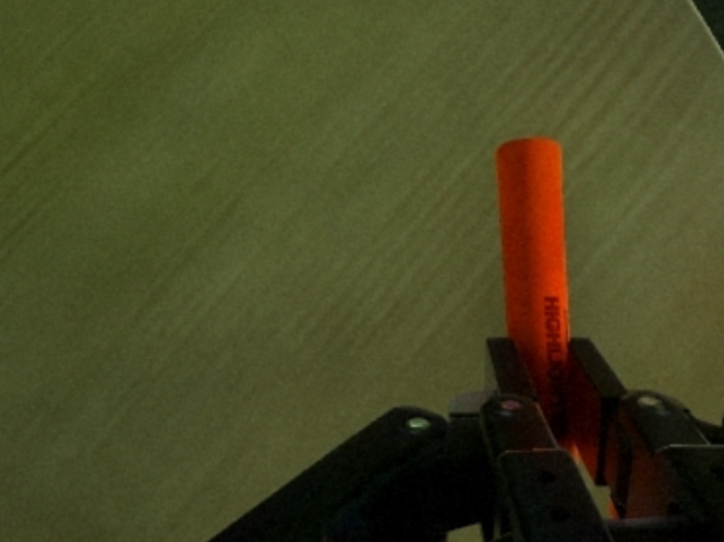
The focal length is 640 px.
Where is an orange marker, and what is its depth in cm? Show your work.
Pixel: (523, 182)
Opposite edges: (505, 302), (567, 299)
Size in the image = √((567 − 505)² + (302 − 299)²) = 62 px
Physical size ≈ 1.6 cm
Distance from the camera = focal length × physical size / size in the image = 640 × 1.6 / 62 = 16.5 cm
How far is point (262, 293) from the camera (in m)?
0.222
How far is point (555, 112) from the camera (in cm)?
23.2
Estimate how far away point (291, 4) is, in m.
0.237
